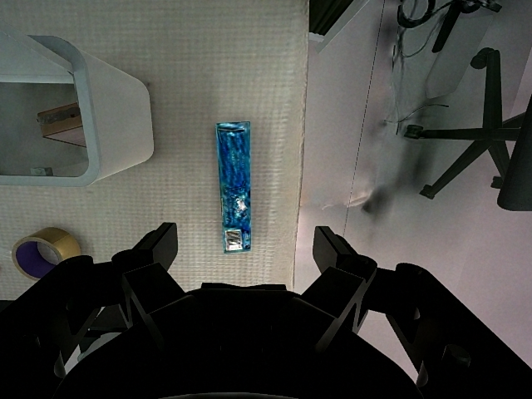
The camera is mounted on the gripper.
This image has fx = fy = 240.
How wide do my fingers need to spread to hold the blue long package? Report lengths in cm. Digits only. Answer: 4.8
Estimate the actual length of the blue long package. Report lengths in cm. Digits only. Answer: 21.0
Tell me how far into the scene the blue long package sits, measured from the camera. Report lengths in cm. Digits only. Answer: 36.8
Tell me the distance between the blue long package at (x=233, y=190) and the tan tape roll at (x=55, y=240). Report lengths in cm. Digits only. Answer: 33.6
Tell me how far into the scene the tan tape roll sits, measured from the camera. Report lengths in cm. Digits only. Answer: 41.8
